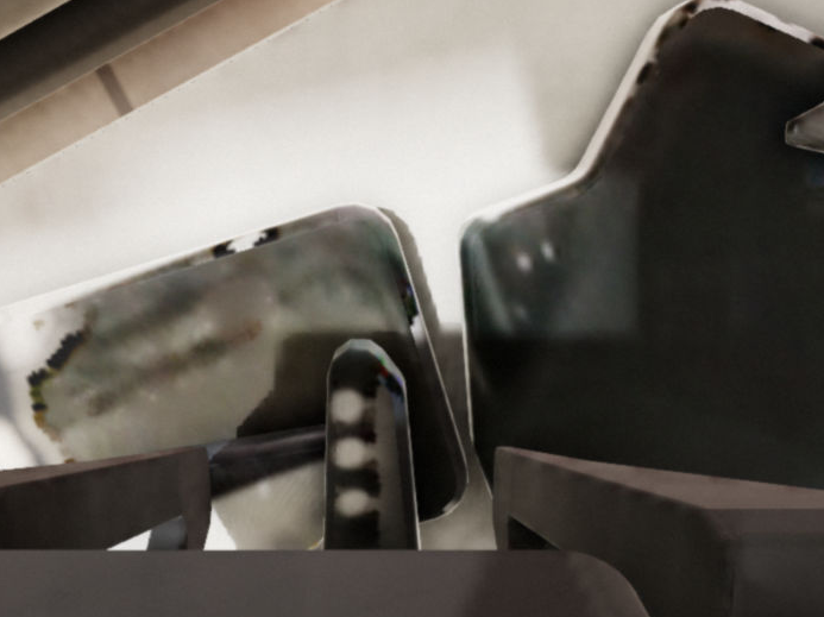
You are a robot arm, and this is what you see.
**If I wanted my jaws lined up with the point at (x=519, y=168), how far would I slide sideways? Answer in cm. Round it.**
3 cm right

**If I wanted my jaws lined up with the point at (x=717, y=195), how far would I slide sideways? Answer in cm. Round it.**
6 cm right

**Tell me whether the jaws would still fall short of the point at (x=717, y=195) once pushed 2 cm along their axis.**
no

**What is the forward (approach-axis) distance from the jaw tips to the point at (x=519, y=168)? Answer in cm. Round it.**
2 cm

